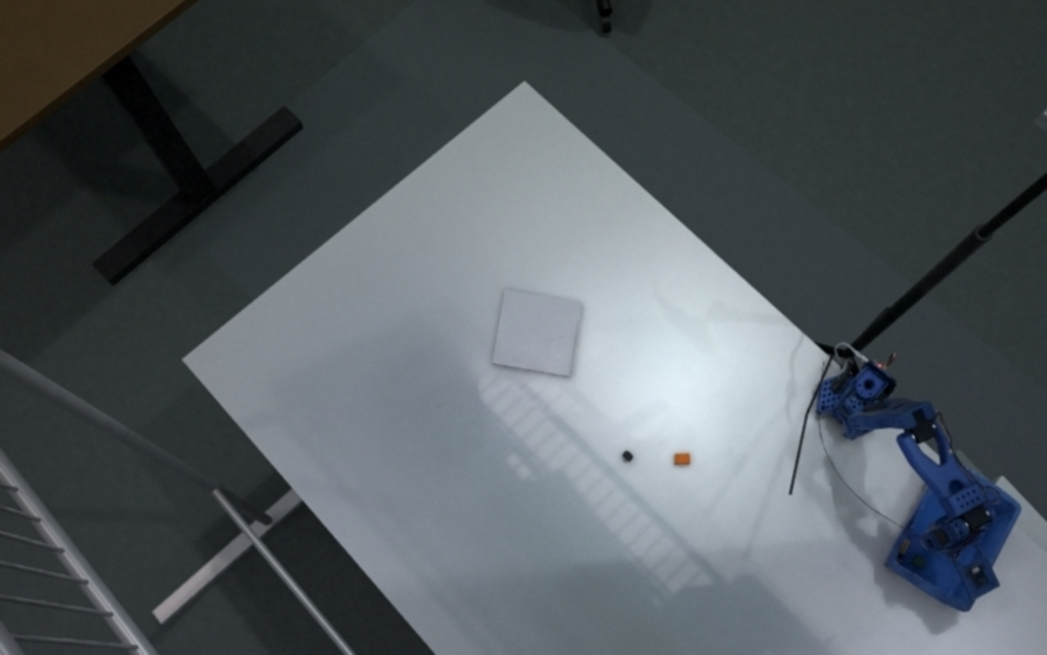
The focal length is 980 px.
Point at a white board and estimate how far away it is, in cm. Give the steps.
Location: (531, 337)
Edge pixels: (498, 327), (576, 340)
Size in pixels = √((576 - 498)² + (340 - 327)²) = 79 px
Real size ≈ 13.5 cm
Distance from the camera = focal length × real size / size in pixels = 980 × 13.5 / 79 = 167.5 cm
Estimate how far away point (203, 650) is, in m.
2.221
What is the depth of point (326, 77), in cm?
273.0
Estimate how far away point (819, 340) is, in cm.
244.8
